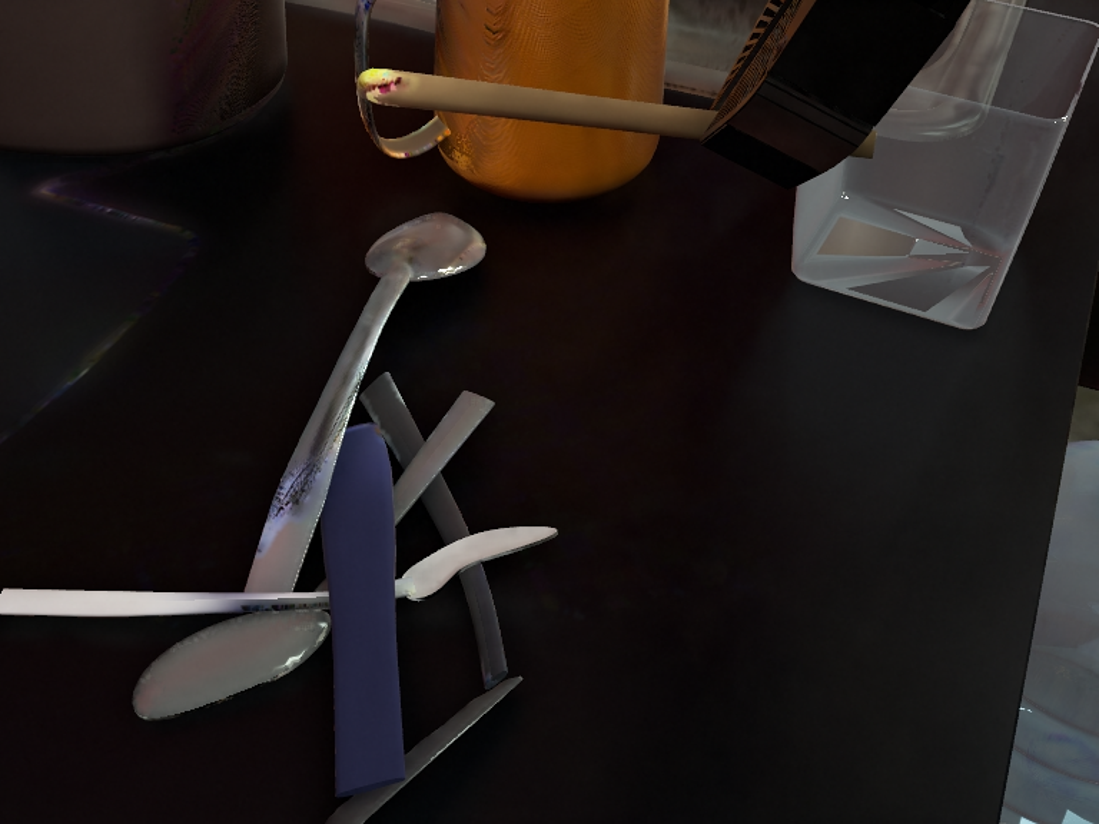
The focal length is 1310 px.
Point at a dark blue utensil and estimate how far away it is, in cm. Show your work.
Location: (354, 477)
Edges: (330, 610), (394, 607)
Apparent size = sqrt((394 - 330)^2 + (610 - 607)^2) = 64 px
Physical size: about 1.6 cm
Distance = focal length * physical size / apparent size = 1310 * 1.6 / 64 = 32.8 cm
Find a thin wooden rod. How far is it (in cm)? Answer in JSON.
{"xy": [533, 103], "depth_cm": 33.7}
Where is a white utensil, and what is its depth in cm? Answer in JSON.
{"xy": [168, 602], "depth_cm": 32.4}
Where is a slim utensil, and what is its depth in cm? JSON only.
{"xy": [364, 806], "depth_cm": 26.9}
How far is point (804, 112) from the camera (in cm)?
28.4
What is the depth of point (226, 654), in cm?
31.2
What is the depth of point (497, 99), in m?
0.339
